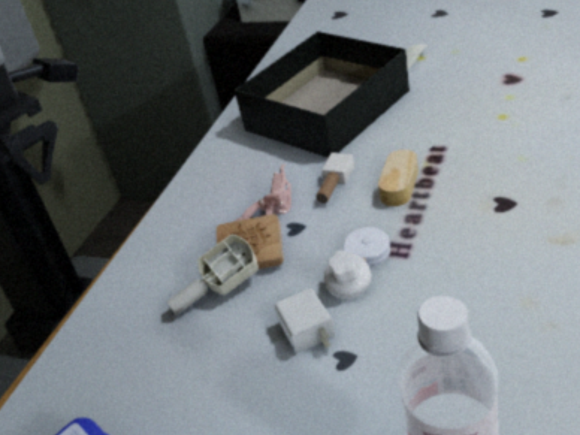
Tell me: the white tape measure at (365, 241) or the black box at (302, 99), which is nearer the camera? -> The white tape measure.
Looking at this photo, is the light wooden oval block at (405, 163) farther from the camera than pixel (328, 389)? -> Yes.
The light wooden oval block at (405, 163) from pixel (553, 97), distance? -> 26 cm.
Between pixel (286, 432) and pixel (377, 202), how much farther out is the latter? -> 23 cm.
How far back from the lens is the cream plastic holder at (223, 256)? -> 83 cm.
Tell which is farther away: pixel (513, 130) or the white charger plug at (292, 313). -> Pixel (513, 130).
Looking at this photo, is pixel (109, 393) farther from the camera than pixel (553, 97)? -> No.
